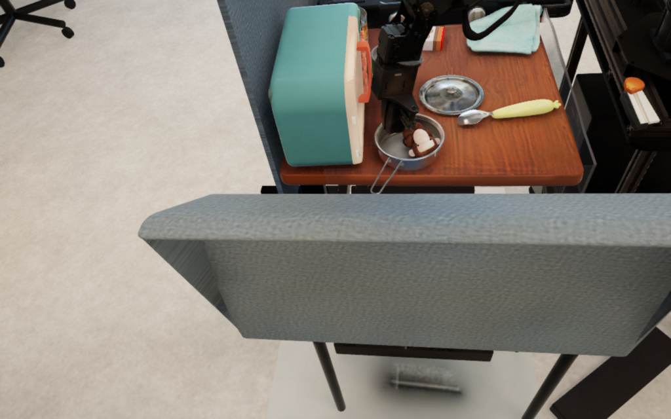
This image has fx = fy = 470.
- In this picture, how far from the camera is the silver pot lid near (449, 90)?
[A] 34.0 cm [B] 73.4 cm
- B
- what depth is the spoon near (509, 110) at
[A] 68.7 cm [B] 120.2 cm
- A
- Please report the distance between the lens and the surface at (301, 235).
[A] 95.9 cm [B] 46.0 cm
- B
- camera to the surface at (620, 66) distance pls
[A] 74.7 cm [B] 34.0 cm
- A
